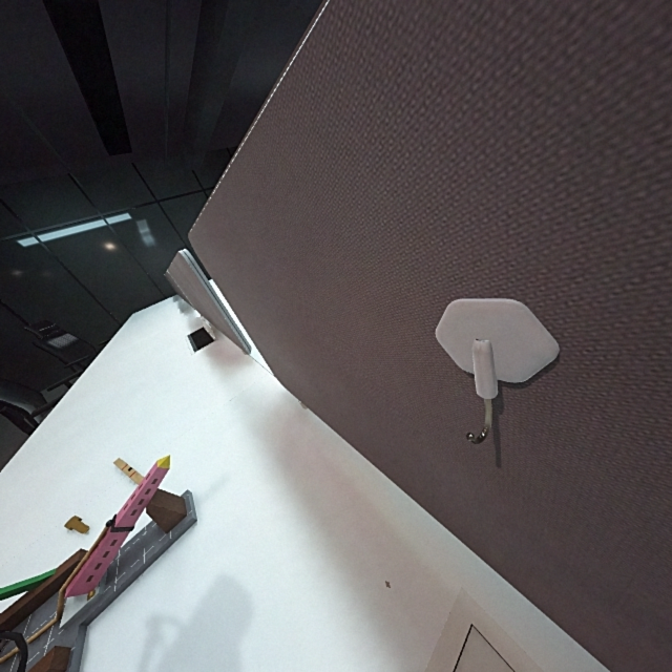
[request] Distance of the surface at <524, 49> from the lens?
a. 0.4 centimeters
b. 0.8 centimeters
c. 1.7 centimeters
d. 3.6 centimeters
[reply] d.
[request] From this vantage point, how far off is the white hook at <492, 350>?
a. 9.2 centimeters
b. 4.6 centimeters
c. 6.5 centimeters
d. 12.9 centimeters
[reply] c.
[request] What distance is the surface at <287, 536> from the camera at?
a. 12.2 centimeters
b. 25.5 centimeters
[reply] b.
[request] What is the depth value of the surface at <396, 242>?
a. 3.4 centimeters
b. 7.2 centimeters
c. 1.6 centimeters
d. 0.7 centimeters
[reply] b.
[request] What's the straight distance from the surface at <396, 242> over to the white hook at <492, 350>?
a. 4.6 centimeters
b. 7.7 centimeters
c. 2.8 centimeters
[reply] a.
[request] What's the straight distance from the surface at <398, 549> over to the surface at <182, 463>?
a. 22.3 centimeters
b. 40.6 centimeters
c. 134.7 centimeters
d. 74.0 centimeters
[reply] b.
[request] How far into the scene is the surface at <182, 463>, counting from the camera?
a. 344.9 centimeters
b. 83.0 centimeters
c. 40.7 centimeters
d. 169.2 centimeters
[reply] c.
[request] How far into the scene is the surface at <366, 407>, counting from the camera?
a. 75.8 centimeters
b. 36.6 centimeters
c. 17.7 centimeters
d. 8.5 centimeters
[reply] c.
